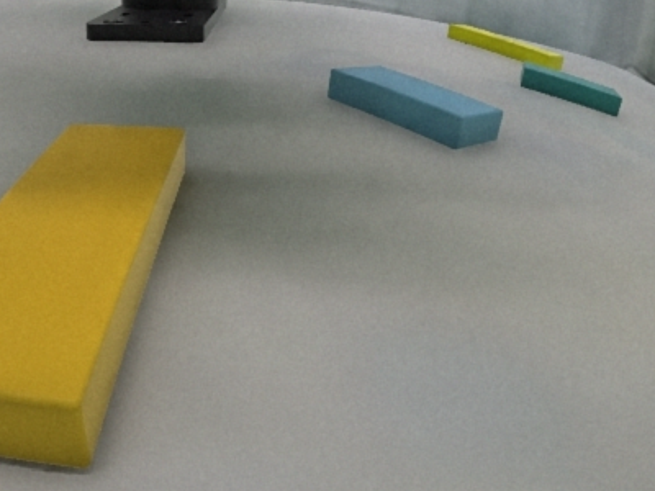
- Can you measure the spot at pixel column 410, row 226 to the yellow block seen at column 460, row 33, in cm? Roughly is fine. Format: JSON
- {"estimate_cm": 38}
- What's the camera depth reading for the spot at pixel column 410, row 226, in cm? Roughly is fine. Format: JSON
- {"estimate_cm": 14}
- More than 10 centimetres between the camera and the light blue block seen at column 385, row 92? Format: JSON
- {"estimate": true}
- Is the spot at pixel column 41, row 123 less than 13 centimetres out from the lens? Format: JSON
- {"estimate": false}
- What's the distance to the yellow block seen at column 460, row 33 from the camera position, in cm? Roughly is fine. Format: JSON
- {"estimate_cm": 47}
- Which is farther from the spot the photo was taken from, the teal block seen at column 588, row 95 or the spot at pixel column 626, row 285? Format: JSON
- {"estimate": "teal block seen at column 588, row 95"}
